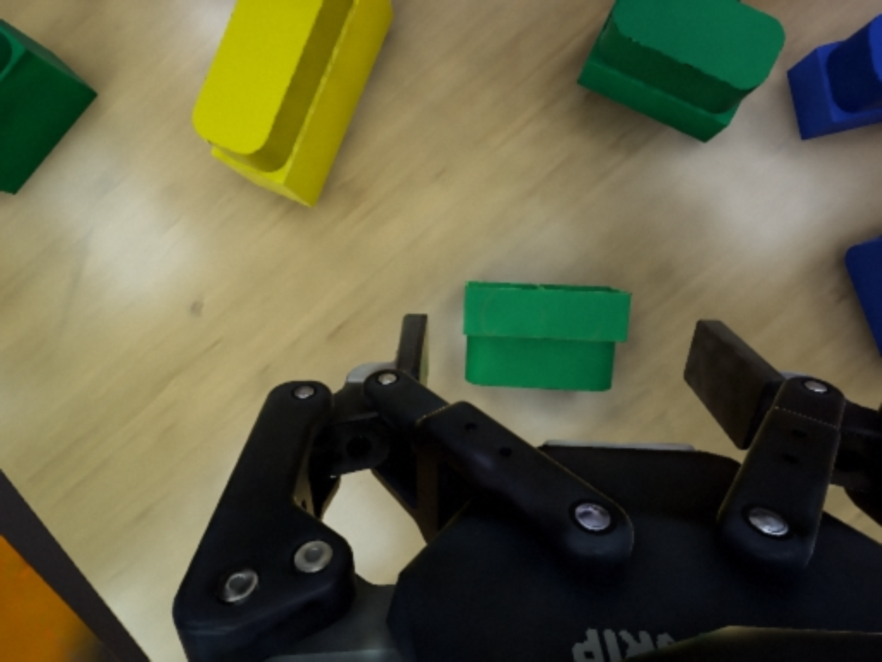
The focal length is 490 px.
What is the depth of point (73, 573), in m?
1.053
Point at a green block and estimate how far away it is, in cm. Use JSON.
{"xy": [695, 62], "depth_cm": 17.5}
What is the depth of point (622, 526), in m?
0.070
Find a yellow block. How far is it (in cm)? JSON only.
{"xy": [267, 52], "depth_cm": 16.5}
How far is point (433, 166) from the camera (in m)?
0.221
